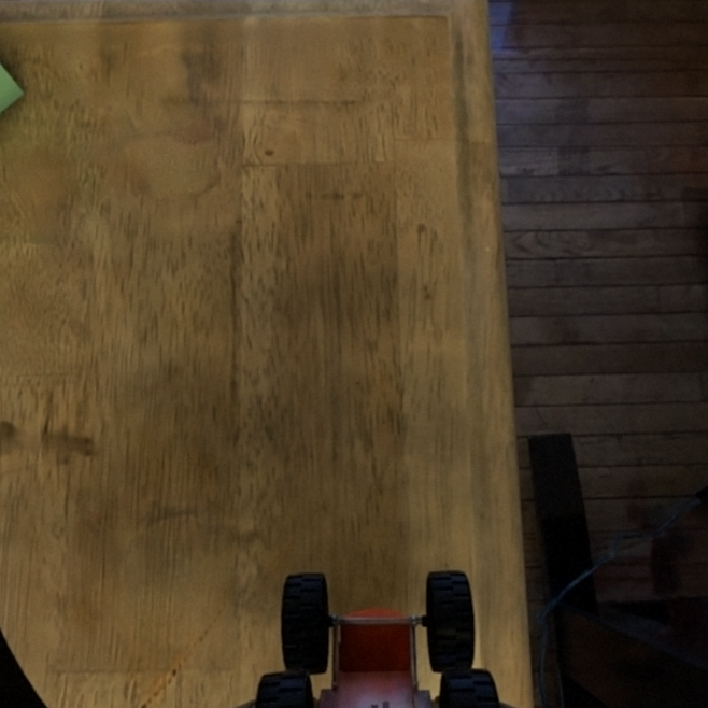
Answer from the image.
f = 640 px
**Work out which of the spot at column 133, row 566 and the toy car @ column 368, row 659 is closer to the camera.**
The toy car @ column 368, row 659.

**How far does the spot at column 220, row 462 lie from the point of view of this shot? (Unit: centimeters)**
24.4 cm.

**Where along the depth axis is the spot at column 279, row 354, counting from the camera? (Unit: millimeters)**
255 mm.

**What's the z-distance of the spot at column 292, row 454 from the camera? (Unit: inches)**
9.6 in.

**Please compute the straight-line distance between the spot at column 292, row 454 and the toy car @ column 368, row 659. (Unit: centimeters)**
8.8 cm.

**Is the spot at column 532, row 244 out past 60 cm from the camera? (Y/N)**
Y.

